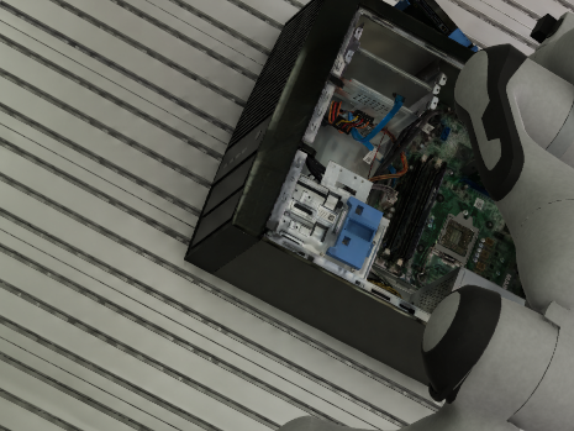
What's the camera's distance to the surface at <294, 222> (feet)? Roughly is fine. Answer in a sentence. It's about 10 ft away.
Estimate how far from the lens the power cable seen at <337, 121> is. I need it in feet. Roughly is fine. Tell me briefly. 10 ft or so.
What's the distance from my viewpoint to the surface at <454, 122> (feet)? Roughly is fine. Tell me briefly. Estimated at 11 ft.
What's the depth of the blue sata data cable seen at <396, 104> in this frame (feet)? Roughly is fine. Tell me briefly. Looks like 10 ft.
